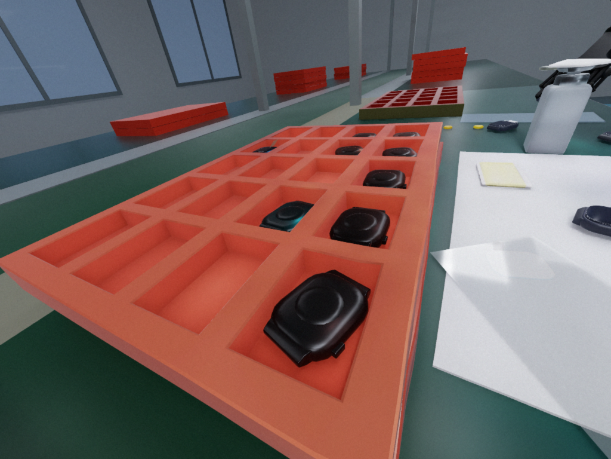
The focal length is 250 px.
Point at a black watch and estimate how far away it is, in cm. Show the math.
Pixel: (329, 307)
Endpoints: (285, 355), (352, 279)
Apparent size = √((352 − 285)² + (355 − 279)²) = 101 px
Physical size ≈ 5.4 cm
Distance from the camera = focal length × physical size ÷ apparent size = 250 × 5.4 ÷ 101 = 13.4 cm
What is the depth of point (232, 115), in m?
1.292
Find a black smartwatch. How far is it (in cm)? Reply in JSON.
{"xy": [601, 223], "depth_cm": 21.9}
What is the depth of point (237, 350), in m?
0.112
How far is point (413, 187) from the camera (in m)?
0.210
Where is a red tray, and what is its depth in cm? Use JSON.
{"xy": [445, 107], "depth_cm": 69.0}
